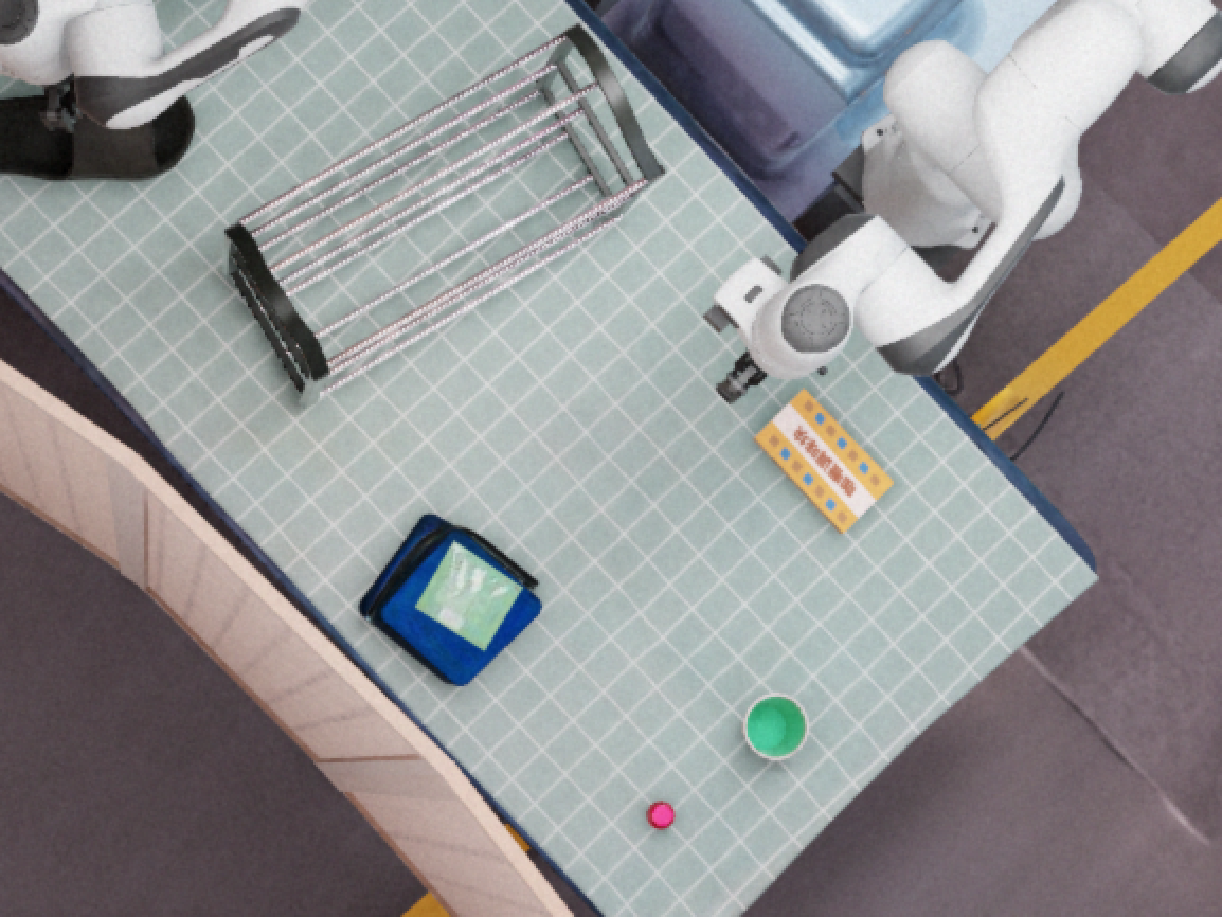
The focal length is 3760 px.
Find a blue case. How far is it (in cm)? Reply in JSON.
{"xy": [397, 602], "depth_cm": 421.6}
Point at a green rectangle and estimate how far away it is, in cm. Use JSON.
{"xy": [464, 589], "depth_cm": 423.0}
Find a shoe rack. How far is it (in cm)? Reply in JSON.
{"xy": [240, 255], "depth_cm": 409.5}
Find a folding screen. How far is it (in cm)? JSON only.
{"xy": [13, 450], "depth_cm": 411.8}
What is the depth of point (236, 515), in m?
4.24
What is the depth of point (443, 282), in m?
4.32
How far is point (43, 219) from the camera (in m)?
4.25
